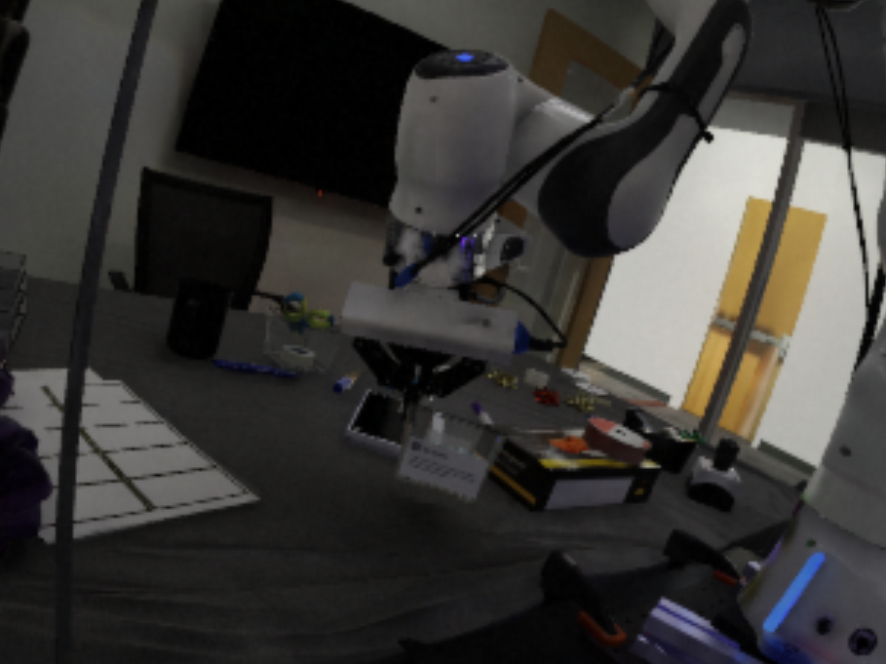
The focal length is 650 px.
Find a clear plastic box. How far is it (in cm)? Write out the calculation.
Location: (469, 446)
Opposite edges: (400, 438), (491, 468)
Size in the image = sqrt((491 - 400)^2 + (468 - 438)^2) = 96 px
Physical size: about 9.1 cm
Depth = focal length * physical size / size in the image = 650 * 9.1 / 96 = 61.6 cm
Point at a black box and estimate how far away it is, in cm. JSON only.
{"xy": [583, 481], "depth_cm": 75.0}
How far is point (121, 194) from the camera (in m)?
2.22
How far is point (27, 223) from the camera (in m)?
2.07
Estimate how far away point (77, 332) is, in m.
0.16
